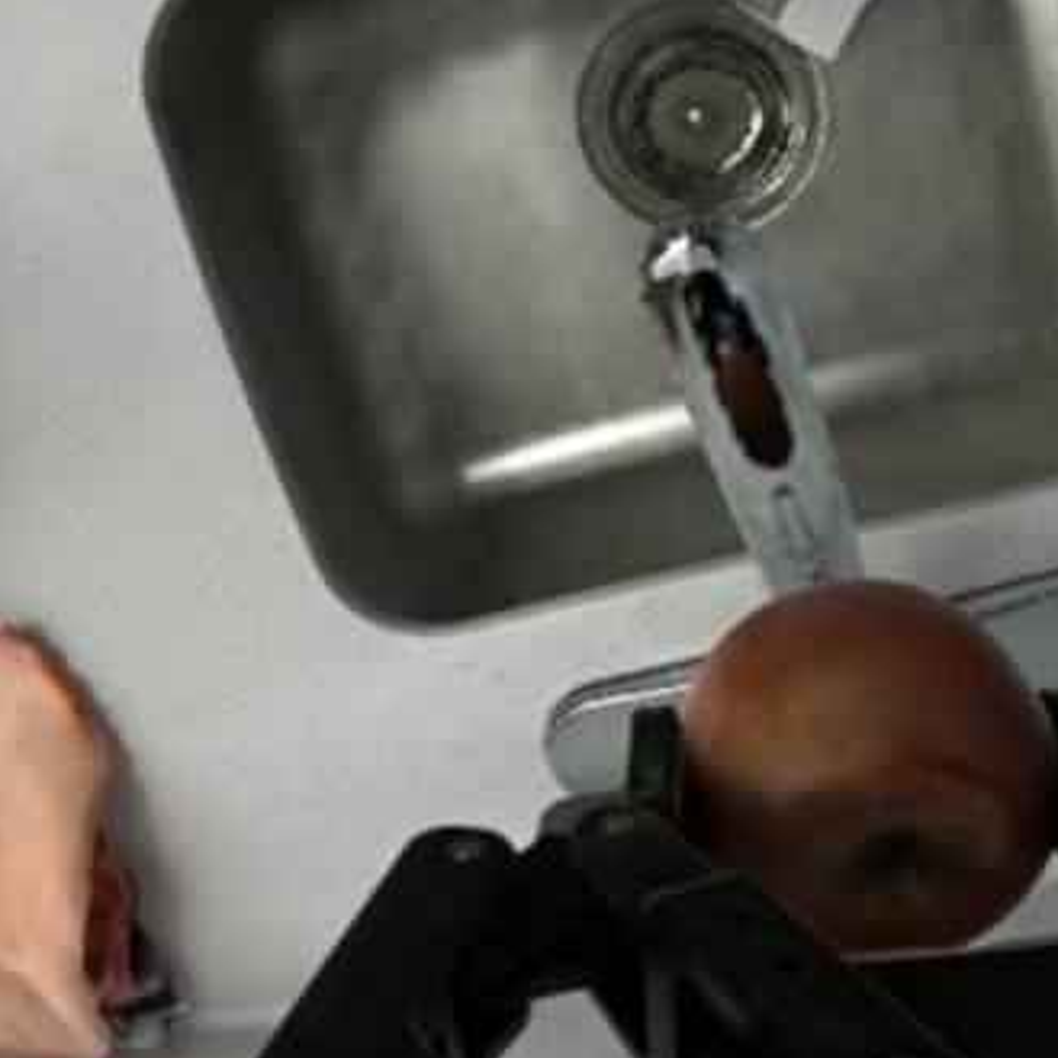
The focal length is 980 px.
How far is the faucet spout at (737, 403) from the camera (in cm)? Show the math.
Actual span ~ 2.4 cm
Edge pixels: (692, 419), (811, 379)
Span in pixels = sqrt((811 - 692)**2 + (419 - 379)**2) = 126 px
Depth = focal length * actual span / span in pixels = 980 * 2.4 / 126 = 18.7 cm
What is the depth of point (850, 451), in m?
0.457
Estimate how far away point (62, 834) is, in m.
0.364
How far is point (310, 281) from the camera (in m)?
0.425
